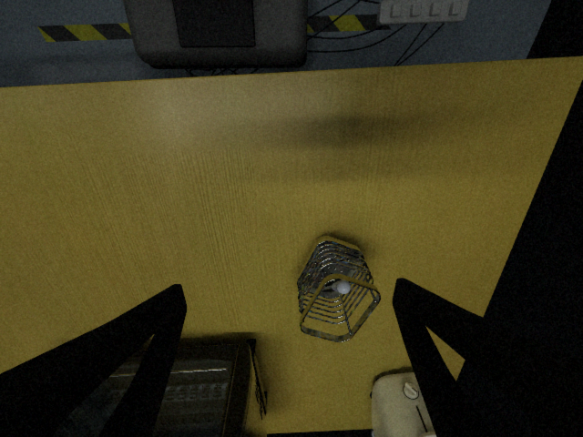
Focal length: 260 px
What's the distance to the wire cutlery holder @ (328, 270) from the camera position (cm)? 41 cm
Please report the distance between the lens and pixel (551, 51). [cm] 82 cm
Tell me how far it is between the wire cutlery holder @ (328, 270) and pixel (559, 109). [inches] 14 in
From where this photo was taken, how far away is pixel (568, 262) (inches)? 27 in
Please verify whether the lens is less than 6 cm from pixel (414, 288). no
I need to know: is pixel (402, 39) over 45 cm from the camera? yes
